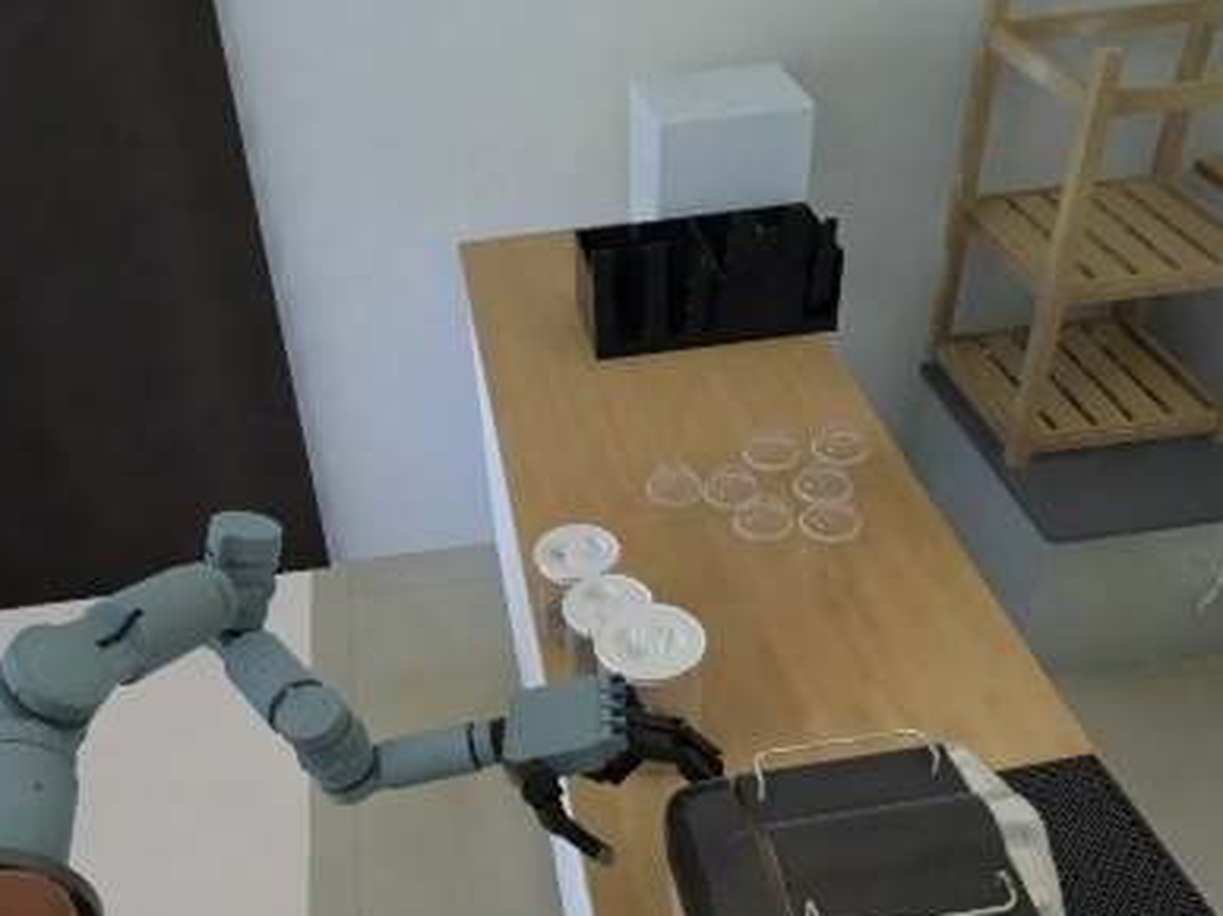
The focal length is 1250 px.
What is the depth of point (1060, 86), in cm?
218.7
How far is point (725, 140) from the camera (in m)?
2.236
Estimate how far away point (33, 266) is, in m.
2.571
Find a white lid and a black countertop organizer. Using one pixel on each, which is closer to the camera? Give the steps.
White lid: at (662, 639), depth ≈ 139.3 cm
Black countertop organizer: at (658, 263), depth ≈ 209.8 cm
Comparison: 139.3 < 209.8
Closer: white lid
